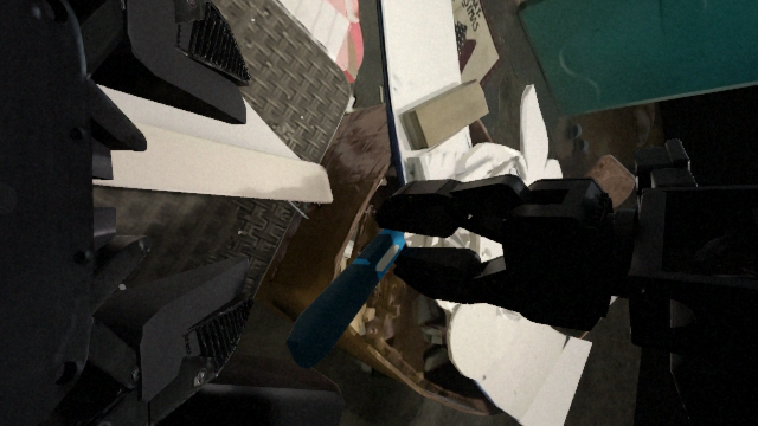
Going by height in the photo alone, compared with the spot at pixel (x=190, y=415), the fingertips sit higher.
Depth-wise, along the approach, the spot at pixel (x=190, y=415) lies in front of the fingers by 23.5cm.
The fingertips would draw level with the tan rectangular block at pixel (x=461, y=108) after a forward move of 31.4cm.
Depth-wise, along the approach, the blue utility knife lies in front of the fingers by 2.5cm.
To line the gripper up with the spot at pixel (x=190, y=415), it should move 21.5cm to the left and 31.5cm down.
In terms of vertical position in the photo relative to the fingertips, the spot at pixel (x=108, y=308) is further down.
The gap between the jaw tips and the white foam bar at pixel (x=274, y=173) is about 11.4cm.
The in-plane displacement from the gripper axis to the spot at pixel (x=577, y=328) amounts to 19.2cm to the right and 8.3cm down.
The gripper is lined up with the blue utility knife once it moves 4.1cm to the right and 7.2cm down.
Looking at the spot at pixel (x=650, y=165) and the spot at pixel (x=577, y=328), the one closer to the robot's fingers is the spot at pixel (x=577, y=328).
